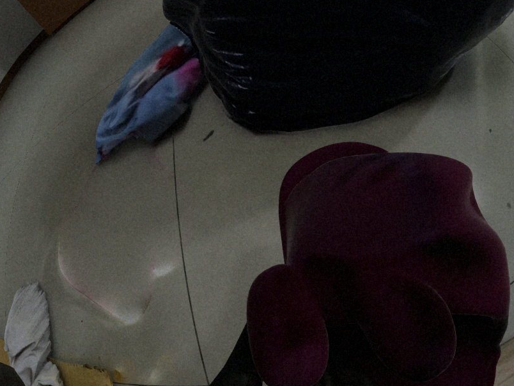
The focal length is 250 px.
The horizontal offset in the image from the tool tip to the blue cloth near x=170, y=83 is 163 millimetres to the left.
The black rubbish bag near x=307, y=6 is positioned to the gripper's right.
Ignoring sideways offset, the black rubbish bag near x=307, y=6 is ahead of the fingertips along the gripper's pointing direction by 171 millimetres.
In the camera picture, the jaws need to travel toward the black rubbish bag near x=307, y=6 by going up.
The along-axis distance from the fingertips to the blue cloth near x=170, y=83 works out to 310 millimetres.
